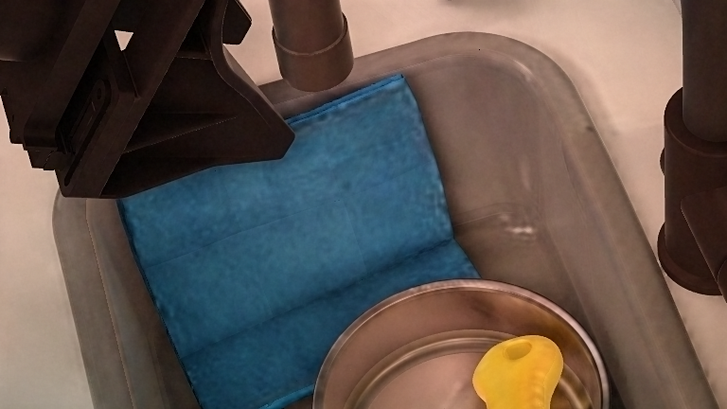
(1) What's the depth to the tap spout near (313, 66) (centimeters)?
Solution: 62.1
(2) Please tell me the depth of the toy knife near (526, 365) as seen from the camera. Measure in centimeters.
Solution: 69.7
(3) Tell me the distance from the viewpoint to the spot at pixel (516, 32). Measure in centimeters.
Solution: 73.5
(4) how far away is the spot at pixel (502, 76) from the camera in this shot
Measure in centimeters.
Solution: 72.5
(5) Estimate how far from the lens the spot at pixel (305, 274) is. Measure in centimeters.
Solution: 73.8
